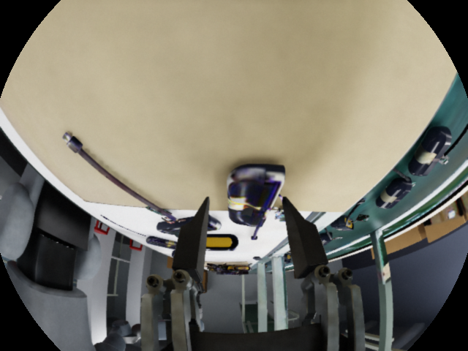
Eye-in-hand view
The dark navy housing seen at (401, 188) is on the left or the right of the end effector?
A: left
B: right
B
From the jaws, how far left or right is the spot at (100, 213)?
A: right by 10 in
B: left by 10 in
B
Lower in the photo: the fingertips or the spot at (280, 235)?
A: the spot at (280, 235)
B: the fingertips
A
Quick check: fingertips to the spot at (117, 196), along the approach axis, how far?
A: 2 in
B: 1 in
B
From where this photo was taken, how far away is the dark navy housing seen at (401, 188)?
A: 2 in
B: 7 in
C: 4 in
B
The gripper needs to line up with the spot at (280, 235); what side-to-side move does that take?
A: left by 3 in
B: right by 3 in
B
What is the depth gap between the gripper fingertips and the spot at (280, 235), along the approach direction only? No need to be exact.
3 in
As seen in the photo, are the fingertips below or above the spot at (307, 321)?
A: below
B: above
B
